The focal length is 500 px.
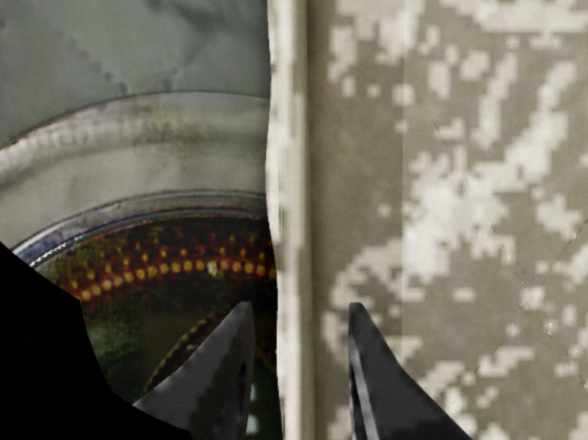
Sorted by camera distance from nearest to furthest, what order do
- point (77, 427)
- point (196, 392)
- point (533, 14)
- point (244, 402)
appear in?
point (77, 427) < point (196, 392) < point (244, 402) < point (533, 14)

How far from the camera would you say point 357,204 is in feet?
0.50

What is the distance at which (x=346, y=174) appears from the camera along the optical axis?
150mm

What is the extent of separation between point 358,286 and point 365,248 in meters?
0.01

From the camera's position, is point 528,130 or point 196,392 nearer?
point 196,392

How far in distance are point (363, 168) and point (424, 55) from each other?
37mm

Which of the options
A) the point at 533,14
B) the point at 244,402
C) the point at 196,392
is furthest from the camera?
the point at 533,14

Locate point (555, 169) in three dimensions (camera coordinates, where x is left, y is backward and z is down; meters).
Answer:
(-0.077, -0.141, -0.015)

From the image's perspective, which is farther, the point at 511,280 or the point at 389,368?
the point at 511,280

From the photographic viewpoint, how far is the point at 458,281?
14.9 centimetres

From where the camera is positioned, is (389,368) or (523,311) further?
(523,311)

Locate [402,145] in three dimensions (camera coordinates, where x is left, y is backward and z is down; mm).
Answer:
(-33, -147, -23)

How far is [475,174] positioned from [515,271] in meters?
0.03

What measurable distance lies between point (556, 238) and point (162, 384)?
0.12 meters

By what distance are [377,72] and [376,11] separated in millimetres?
18

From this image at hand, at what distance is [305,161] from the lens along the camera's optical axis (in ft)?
0.48

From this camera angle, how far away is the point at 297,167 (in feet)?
0.48

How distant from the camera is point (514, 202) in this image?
0.14m

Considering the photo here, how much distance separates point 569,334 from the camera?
0.15 meters

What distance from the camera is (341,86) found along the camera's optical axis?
5.77 inches

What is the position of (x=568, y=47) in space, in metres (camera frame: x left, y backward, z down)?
(-0.078, -0.136, -0.049)

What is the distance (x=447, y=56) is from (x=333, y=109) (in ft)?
0.12

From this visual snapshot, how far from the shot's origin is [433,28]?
14.0 centimetres
